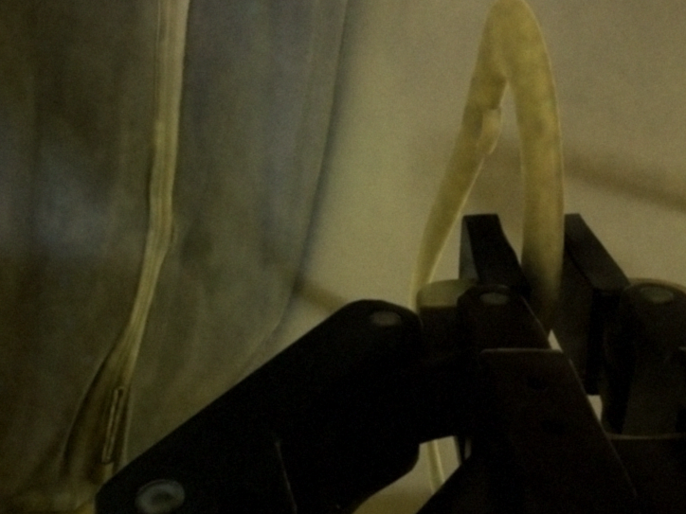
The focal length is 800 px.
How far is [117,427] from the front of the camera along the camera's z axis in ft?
1.24

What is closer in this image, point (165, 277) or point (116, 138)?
point (116, 138)

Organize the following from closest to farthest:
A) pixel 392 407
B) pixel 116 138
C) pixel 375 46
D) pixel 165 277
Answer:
pixel 392 407
pixel 116 138
pixel 165 277
pixel 375 46

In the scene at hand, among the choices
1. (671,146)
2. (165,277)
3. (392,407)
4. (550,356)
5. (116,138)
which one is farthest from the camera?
(671,146)

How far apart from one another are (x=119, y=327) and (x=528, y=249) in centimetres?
24.9

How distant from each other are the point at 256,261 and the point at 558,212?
1.334 feet

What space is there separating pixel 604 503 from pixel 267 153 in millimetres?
472

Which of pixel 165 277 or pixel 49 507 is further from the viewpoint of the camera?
pixel 165 277

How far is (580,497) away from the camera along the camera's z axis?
0.08m

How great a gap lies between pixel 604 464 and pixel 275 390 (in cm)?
4.2

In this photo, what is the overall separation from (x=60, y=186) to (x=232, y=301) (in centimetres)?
19.6

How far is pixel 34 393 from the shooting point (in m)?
0.32

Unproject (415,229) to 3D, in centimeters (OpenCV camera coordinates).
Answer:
(5.6, -2.1, 61.4)

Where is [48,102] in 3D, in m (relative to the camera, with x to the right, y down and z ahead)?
(-0.118, -0.062, 0.318)

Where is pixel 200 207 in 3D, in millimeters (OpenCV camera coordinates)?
(-79, -27, 438)

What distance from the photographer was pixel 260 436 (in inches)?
3.81

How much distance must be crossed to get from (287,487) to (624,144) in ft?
1.86

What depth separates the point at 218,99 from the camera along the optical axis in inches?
17.77

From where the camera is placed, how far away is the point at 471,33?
2.106 feet

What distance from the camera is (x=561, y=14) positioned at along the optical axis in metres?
0.63

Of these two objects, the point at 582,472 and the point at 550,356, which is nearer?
the point at 582,472

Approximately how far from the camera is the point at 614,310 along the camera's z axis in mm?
137

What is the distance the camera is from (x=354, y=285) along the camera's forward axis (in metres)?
0.61
